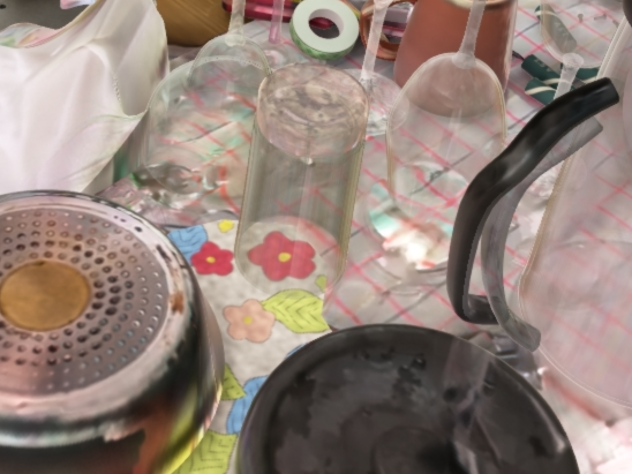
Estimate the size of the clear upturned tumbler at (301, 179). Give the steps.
Real size ≈ 14.6 cm
Edge pixels: (283, 298), (319, 63)
Apparent size = √((319 − 283)² + (298 − 63)²) = 238 px
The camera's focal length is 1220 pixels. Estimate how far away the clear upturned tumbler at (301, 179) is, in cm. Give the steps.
Depth = focal length × real size / apparent size = 1220 × 14.6 / 238 = 74.8 cm
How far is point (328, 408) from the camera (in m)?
0.639
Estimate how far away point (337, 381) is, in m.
0.652
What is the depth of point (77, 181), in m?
0.780
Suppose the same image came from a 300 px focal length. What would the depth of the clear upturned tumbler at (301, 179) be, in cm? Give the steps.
Depth = focal length × real size / apparent size = 300 × 14.6 / 238 = 18.4 cm
